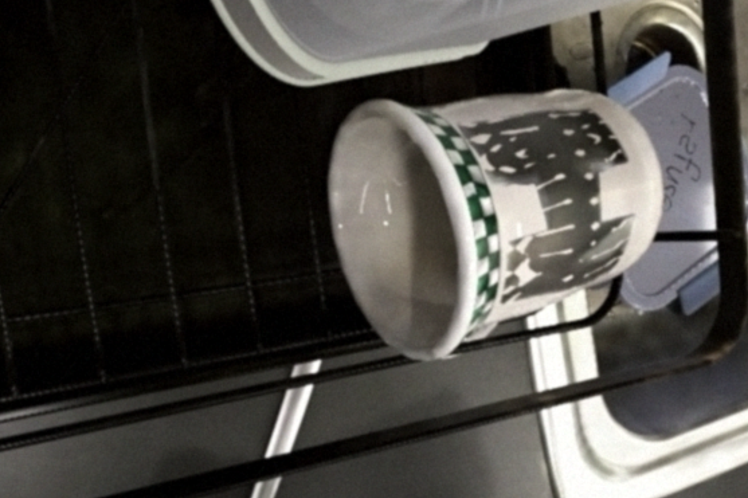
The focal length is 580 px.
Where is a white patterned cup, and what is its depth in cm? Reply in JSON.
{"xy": [430, 212], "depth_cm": 23.4}
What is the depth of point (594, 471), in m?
0.33
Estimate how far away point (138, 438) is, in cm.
25.2
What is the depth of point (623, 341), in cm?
49.0
